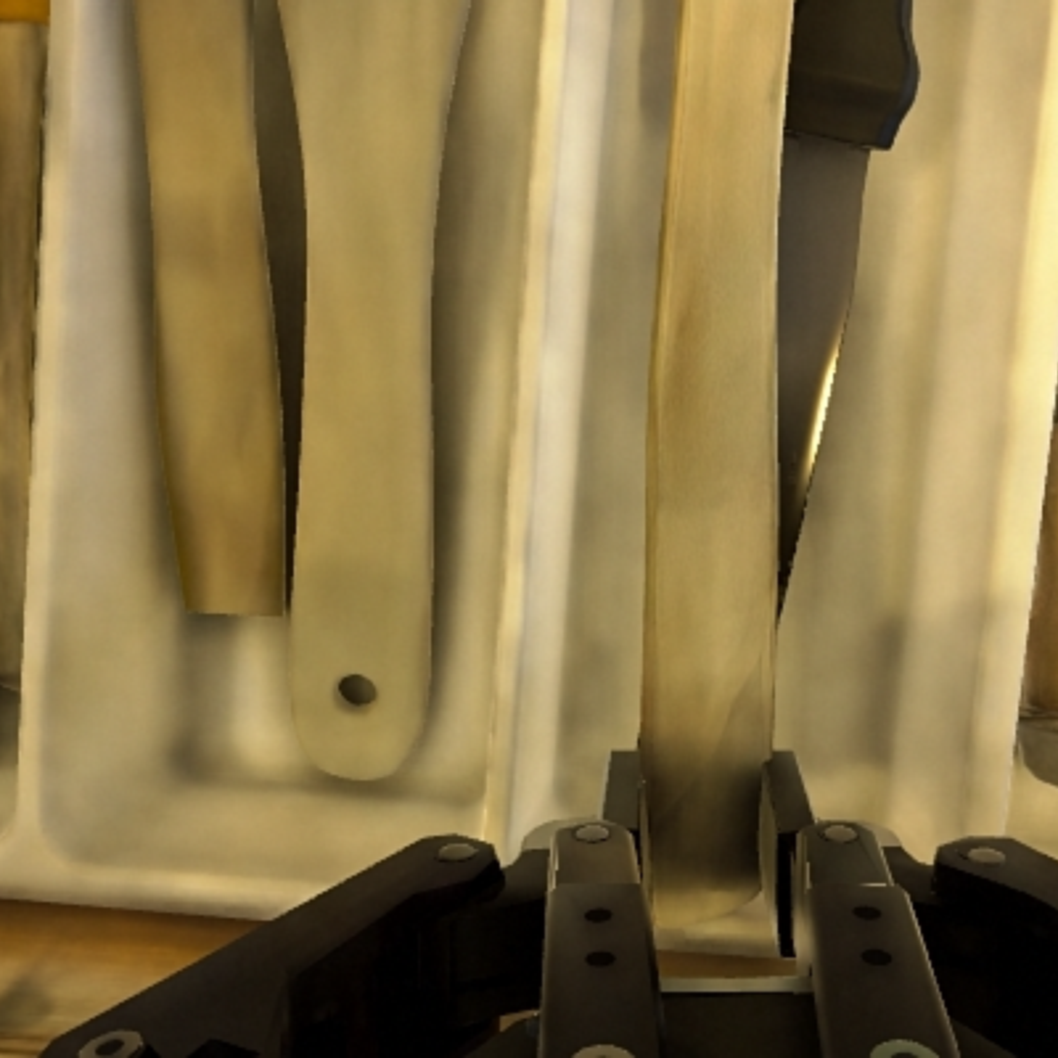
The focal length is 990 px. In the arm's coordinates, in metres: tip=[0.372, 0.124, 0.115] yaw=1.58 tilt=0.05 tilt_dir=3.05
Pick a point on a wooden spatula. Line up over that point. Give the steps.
Wooden spatula: pixel (223, 551)
Where the gripper would land: (696, 736)
Offset right in the picture ≈ -0.108 m
Offset up in the picture ≈ 0.043 m
Picture right, in the arm's axes = (cos(yaw), sin(yaw)) = (cos(1.58), sin(1.58)) = (-0.009, 1.000)
Picture up, in the arm's axes = (-sin(yaw), cos(yaw)) = (-1.000, -0.009)
Move = offset right × picture right + offset up × picture up = -0.108 × (-0.009, 1.000) + 0.043 × (-1.000, -0.009) = (-0.042, -0.108) m
Target = tip + move = (0.372, 0.124) + (-0.042, -0.108) = (0.330, 0.016) m
Distance to move = √((-0.042)² + (-0.108)²) = 0.116 m
Lined up before the move (within 0.02 m)? 0.116 ≥ 0.02, so no
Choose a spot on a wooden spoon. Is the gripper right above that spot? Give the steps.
Wooden spoon: pixel (350, 59)
Where the gripper would land: (696, 736)
Offset right in the picture ≈ -0.070 m
Offset up in the picture ≈ 0.143 m
Picture right, in the arm's axes = (cos(yaw), sin(yaw)) = (cos(1.58), sin(1.58)) = (-0.009, 1.000)
Picture up, in the arm's axes = (-sin(yaw), cos(yaw)) = (-1.000, -0.009)
Move = offset right × picture right + offset up × picture up = -0.070 × (-0.009, 1.000) + 0.143 × (-1.000, -0.009) = (-0.142, -0.071) m
Target = tip + move = (0.372, 0.124) + (-0.142, -0.071) = (0.230, 0.053) m
Distance to move = √((-0.142)² + (-0.071)²) = 0.159 m
Lined up (within 0.02 m)? 0.159 ≥ 0.02, so no
